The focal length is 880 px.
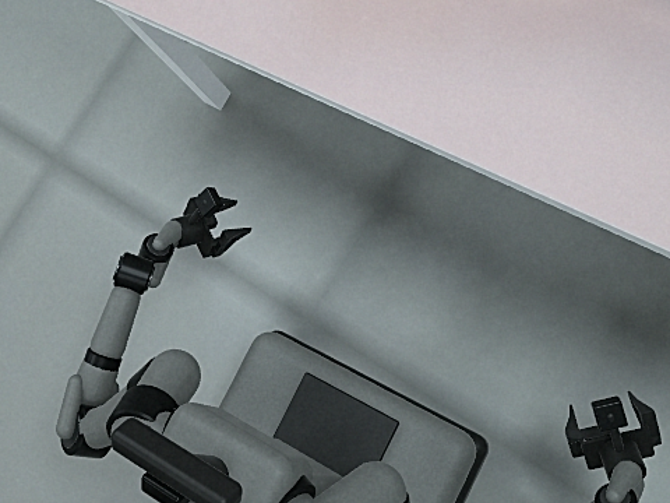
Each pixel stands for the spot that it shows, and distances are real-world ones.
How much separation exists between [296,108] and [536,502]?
0.982m

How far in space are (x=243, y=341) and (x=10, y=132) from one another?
2.868ft

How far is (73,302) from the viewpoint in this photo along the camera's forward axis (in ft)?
6.764

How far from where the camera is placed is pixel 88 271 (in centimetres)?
207.1

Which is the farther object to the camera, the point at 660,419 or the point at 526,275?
the point at 526,275

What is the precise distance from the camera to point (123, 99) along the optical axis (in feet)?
7.105

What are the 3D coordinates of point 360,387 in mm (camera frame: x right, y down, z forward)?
(47, 250, 1644)

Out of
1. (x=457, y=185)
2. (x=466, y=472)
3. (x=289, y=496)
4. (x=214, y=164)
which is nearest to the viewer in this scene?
(x=289, y=496)

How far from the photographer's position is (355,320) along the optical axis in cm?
187.1

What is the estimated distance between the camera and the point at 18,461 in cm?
199.8

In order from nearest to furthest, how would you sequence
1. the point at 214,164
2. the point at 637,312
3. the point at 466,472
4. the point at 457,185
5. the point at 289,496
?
the point at 289,496 → the point at 466,472 → the point at 637,312 → the point at 457,185 → the point at 214,164

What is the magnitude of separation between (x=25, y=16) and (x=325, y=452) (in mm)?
1469

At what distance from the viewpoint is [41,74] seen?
2.255 m

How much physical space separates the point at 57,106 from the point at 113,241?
1.367 ft

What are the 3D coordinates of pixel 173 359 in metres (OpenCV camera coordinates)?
(-0.247, 0.165, 1.348)

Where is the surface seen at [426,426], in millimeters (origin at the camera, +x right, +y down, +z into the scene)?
(161, 310, 1594)

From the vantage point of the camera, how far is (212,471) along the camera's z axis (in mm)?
1050

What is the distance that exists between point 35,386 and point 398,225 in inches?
36.26

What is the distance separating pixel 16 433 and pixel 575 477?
4.022 ft

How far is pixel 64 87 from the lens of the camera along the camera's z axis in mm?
2224

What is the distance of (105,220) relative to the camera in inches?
82.44

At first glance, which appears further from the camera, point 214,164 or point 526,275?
point 214,164
